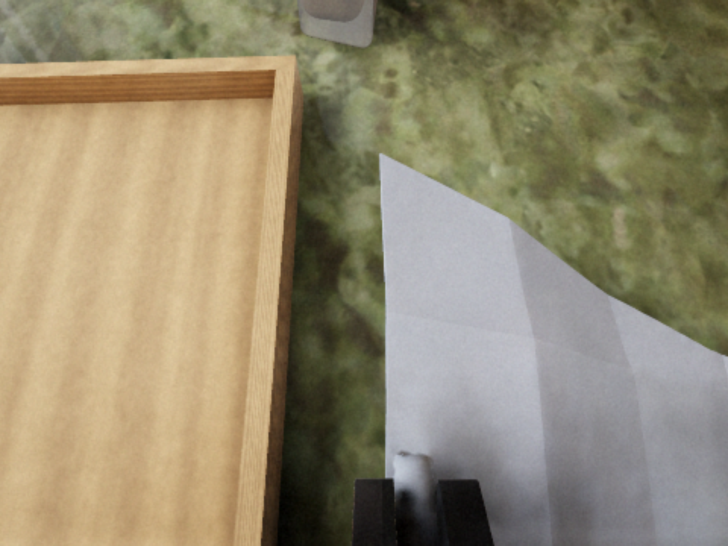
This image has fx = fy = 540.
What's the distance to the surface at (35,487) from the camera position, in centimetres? 18.3
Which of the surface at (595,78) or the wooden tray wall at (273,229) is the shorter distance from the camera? wooden tray wall at (273,229)
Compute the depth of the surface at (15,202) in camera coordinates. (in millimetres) 232
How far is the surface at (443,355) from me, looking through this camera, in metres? 0.138
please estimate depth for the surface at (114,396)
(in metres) 0.195
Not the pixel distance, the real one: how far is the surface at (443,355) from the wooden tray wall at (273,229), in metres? 0.091
